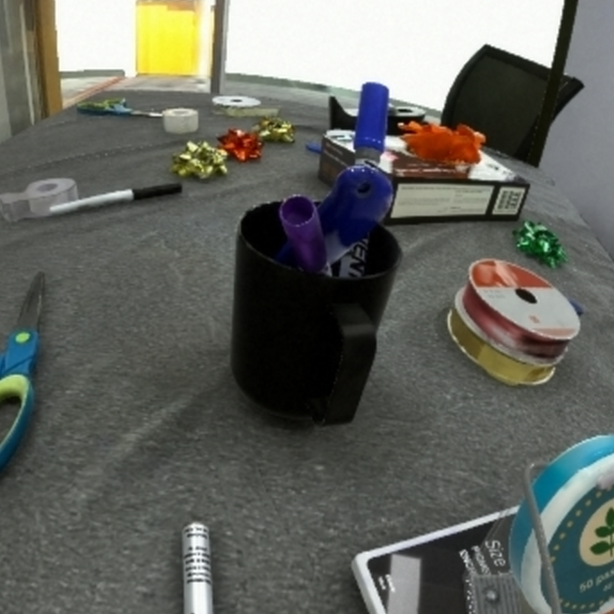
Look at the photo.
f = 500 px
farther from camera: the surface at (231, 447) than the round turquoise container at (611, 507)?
yes
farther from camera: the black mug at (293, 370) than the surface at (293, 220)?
yes
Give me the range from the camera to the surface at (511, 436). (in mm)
310
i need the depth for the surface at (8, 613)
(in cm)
15.9
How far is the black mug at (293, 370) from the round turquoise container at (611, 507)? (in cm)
16.0
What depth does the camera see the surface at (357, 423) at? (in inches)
11.5
